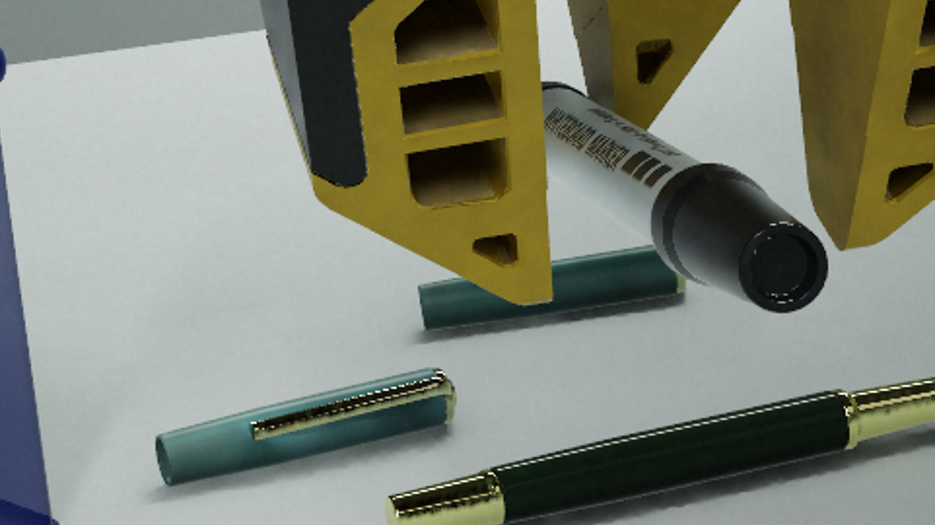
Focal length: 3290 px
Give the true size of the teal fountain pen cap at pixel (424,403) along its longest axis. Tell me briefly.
It's 6.3 cm long.

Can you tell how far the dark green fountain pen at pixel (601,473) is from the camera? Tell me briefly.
That's 60.9 cm.

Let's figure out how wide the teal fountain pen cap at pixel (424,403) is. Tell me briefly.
About 1.3 cm across.

